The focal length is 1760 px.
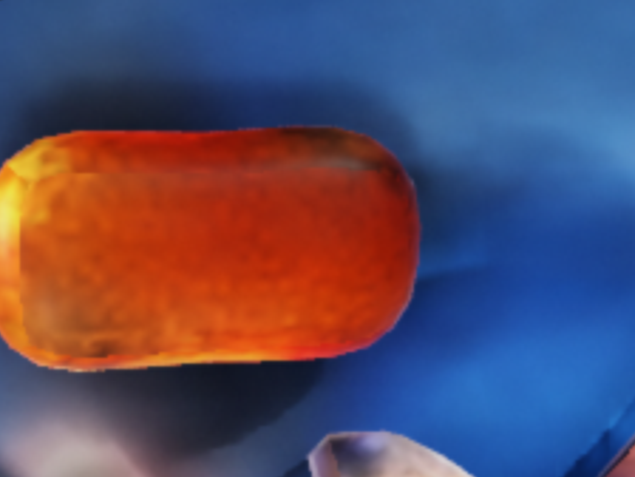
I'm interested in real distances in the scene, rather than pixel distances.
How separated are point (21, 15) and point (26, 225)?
2.5 cm

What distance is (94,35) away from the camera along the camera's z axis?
0.615 feet

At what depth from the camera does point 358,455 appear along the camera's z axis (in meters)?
0.194

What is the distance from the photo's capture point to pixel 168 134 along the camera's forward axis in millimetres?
184

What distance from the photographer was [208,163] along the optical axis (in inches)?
7.18

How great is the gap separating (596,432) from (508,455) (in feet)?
0.034

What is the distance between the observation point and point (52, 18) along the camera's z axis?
187 mm

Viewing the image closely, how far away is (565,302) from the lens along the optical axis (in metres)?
0.208

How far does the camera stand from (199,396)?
0.664 feet

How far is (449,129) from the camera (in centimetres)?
20.1

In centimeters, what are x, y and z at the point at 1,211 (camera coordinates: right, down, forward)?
(-3.2, -0.3, 17.8)

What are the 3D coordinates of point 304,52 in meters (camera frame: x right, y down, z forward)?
(-0.001, -0.020, 0.193)

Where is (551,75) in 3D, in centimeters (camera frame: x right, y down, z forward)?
(2.6, -1.8, 19.9)

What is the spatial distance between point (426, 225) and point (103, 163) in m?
0.044

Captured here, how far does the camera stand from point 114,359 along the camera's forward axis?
184 mm

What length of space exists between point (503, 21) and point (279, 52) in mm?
25
